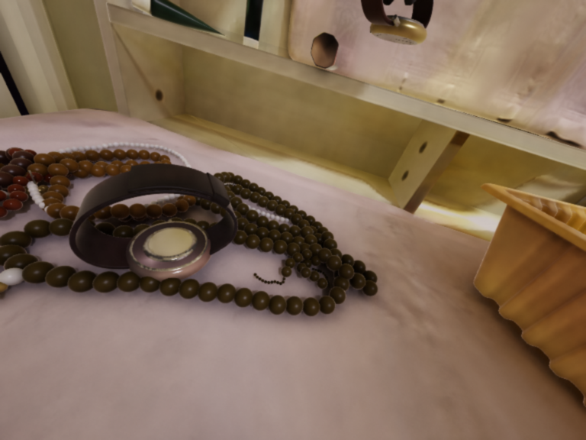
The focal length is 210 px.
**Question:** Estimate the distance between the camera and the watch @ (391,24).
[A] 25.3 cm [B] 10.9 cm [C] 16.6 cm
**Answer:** B

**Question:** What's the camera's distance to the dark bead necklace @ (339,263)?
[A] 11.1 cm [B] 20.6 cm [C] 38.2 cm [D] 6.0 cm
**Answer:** A

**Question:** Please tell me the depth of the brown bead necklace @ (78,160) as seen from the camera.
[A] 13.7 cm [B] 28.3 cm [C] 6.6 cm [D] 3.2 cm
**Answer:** A

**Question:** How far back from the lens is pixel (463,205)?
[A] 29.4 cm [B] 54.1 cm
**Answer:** A

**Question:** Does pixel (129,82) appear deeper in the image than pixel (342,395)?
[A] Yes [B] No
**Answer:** A

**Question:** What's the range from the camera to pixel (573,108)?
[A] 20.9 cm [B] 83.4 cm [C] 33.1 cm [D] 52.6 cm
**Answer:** A

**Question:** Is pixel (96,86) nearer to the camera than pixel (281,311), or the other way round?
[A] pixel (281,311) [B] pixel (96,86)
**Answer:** A

